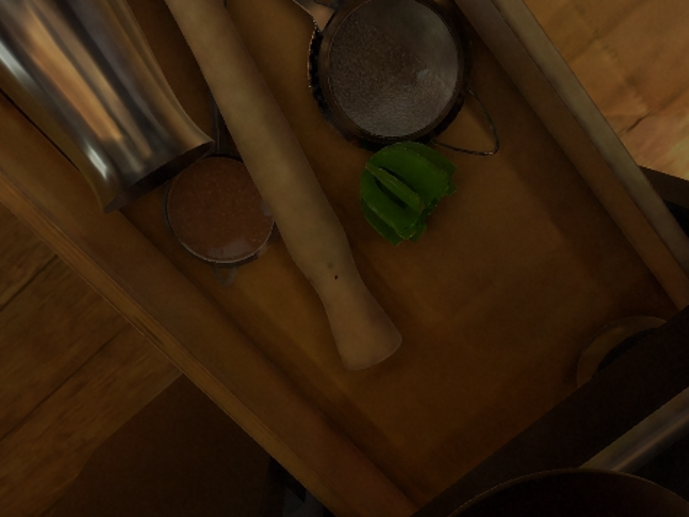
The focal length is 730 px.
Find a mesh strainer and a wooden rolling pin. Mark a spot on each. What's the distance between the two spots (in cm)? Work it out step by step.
Mesh strainer: at (379, 63), depth: about 39.4 cm
Wooden rolling pin: at (353, 324), depth: about 46.6 cm
Difference in the image plane: about 13.9 cm
Depth difference = 46.6 - 39.4 = 7.2 cm
Straight-line distance = sqrt(difference in the image plane^2 + depth difference^2) = sqrt(13.9^2 + 7.2^2) = 15.7 cm
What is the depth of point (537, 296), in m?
0.51
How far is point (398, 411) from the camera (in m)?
0.53
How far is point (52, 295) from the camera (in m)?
1.09
